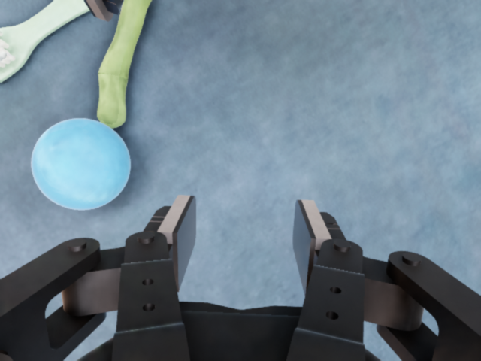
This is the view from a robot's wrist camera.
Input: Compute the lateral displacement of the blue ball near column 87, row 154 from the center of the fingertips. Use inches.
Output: Left by 3.9 inches
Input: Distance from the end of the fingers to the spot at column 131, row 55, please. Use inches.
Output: 7.3 inches
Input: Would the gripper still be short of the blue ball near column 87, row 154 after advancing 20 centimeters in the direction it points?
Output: No
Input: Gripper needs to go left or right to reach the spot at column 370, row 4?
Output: Right
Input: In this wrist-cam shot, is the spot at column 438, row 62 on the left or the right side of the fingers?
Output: Right
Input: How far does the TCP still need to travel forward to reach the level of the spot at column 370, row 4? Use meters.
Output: 0.170 meters
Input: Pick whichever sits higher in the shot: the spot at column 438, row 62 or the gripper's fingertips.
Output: The spot at column 438, row 62
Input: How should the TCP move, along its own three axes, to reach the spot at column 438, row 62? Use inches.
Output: Right by 5.6 inches / up by 2.3 inches / forward by 6.3 inches
